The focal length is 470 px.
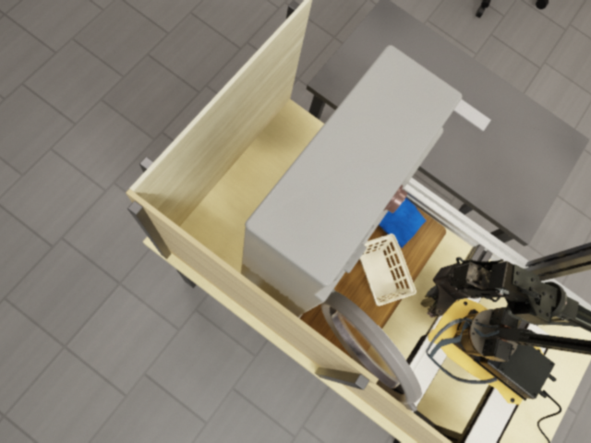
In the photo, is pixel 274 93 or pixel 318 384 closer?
pixel 274 93

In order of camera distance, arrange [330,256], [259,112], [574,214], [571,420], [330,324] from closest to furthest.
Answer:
[330,256] → [330,324] → [259,112] → [571,420] → [574,214]

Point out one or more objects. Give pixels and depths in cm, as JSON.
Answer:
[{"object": "white plastic basket", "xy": [371, 260], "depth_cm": 114.8}, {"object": "washing machine", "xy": [338, 213], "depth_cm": 66.2}]

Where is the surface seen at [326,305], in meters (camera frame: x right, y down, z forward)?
(0.058, 0.159, 0.892)

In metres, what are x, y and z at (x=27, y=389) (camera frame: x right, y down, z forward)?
(-0.997, 0.626, 1.754)

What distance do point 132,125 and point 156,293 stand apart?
0.755 m

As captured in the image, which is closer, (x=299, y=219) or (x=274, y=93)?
(x=299, y=219)

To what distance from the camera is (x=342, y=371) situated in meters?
0.935

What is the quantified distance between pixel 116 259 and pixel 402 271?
1249 millimetres

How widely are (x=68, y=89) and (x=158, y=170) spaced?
1.511m

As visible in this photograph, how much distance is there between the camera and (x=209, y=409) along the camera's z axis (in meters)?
1.816

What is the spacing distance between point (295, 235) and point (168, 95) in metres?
1.708

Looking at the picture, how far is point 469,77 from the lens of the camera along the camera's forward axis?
1483 millimetres

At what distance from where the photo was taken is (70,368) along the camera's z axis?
1792 millimetres

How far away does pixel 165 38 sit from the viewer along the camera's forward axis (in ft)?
7.273

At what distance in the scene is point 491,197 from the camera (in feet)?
4.533

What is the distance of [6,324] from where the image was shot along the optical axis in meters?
1.804

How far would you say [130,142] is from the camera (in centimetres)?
206.0
